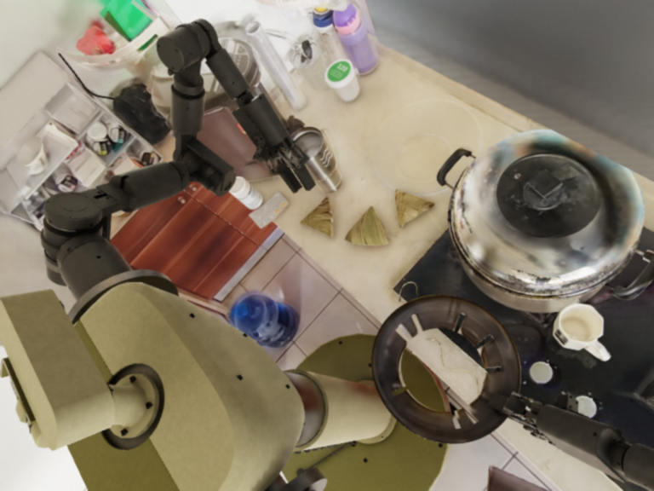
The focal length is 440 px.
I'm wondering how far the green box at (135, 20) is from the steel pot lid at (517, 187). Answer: 107.1 cm
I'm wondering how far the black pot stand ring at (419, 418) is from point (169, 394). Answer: 46.1 cm
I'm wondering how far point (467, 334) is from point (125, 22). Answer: 118.0 cm
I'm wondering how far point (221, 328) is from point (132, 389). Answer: 15.6 cm
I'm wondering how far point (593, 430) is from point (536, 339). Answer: 36.7 cm
